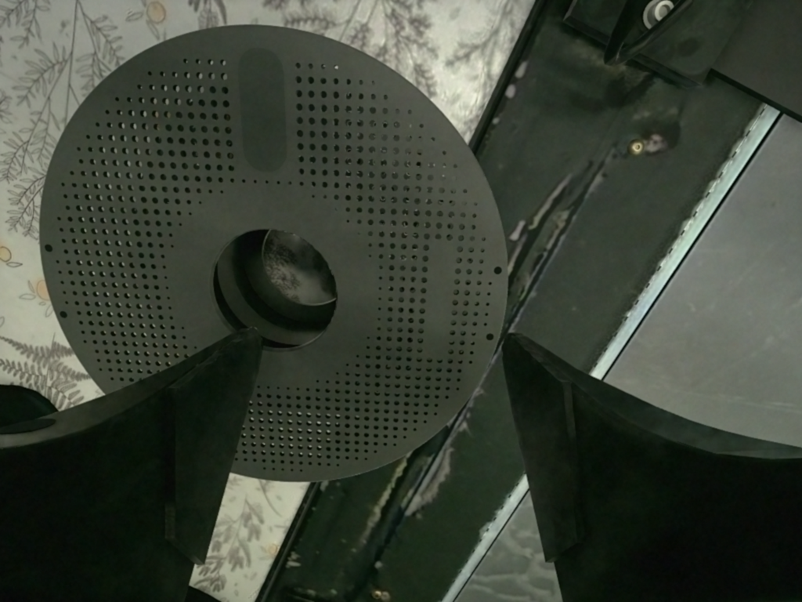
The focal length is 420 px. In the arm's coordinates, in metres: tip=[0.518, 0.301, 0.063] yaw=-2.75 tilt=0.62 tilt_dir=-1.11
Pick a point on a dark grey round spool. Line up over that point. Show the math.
Dark grey round spool: pixel (294, 115)
Where the gripper would land: (395, 256)
Gap right in the image ~ -0.037 m
Gap up in the image ~ 0.068 m
Image right, in the arm's axes = (cos(yaw), sin(yaw)) = (cos(-2.75), sin(-2.75)) = (-0.924, -0.382)
Image up, in the arm's axes = (-sin(yaw), cos(yaw)) = (0.382, -0.924)
Move = gap right * image right + gap up * image up = -0.037 * (-0.924, -0.382) + 0.068 * (0.382, -0.924) = (0.060, -0.049) m
Target = tip + move = (0.518, 0.301) + (0.060, -0.049) = (0.578, 0.252) m
Length of the move = sqrt(0.060**2 + (-0.049)**2) = 0.077 m
Lined up already (within 0.02 m)? 0.077 >= 0.02, so no
